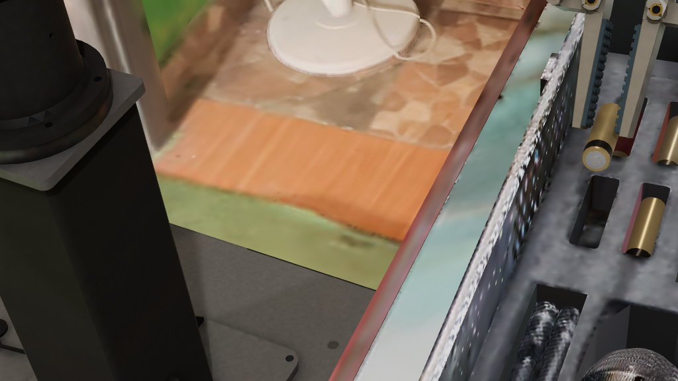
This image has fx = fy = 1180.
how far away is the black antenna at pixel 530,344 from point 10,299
0.631 m

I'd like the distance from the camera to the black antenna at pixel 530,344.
0.562 m

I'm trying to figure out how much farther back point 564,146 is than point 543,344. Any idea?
0.091 m

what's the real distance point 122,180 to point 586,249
0.497 m

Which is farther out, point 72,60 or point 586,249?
point 72,60

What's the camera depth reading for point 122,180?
0.987 m

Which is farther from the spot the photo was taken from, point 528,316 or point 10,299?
point 10,299

